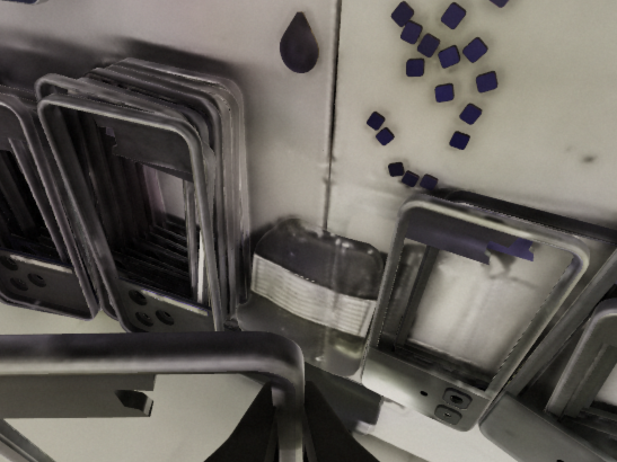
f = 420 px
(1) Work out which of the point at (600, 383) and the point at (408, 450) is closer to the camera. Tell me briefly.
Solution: The point at (600, 383) is nearer the lens.
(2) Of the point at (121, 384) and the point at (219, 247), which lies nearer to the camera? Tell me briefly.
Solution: The point at (121, 384) is nearer the lens.
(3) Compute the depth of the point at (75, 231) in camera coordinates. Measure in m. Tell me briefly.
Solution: Maybe 0.276m.
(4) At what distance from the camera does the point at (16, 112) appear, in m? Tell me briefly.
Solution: Roughly 0.205m.
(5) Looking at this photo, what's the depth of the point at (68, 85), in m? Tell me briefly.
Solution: Maybe 0.198m.
